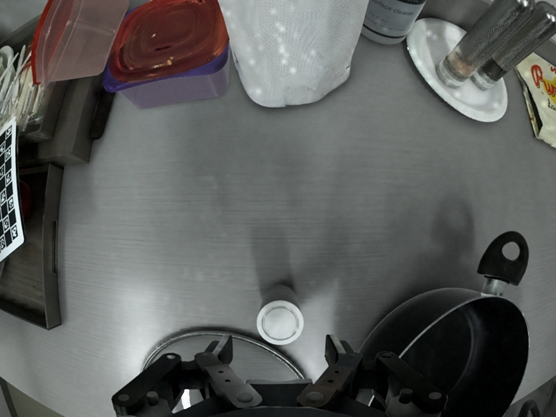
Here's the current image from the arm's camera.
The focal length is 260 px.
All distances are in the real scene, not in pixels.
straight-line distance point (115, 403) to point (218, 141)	12 in
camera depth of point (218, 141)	12 in
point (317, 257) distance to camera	12 in
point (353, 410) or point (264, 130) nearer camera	point (353, 410)
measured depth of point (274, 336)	8 in
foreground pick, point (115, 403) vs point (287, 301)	point (115, 403)
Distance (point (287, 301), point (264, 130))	8 in
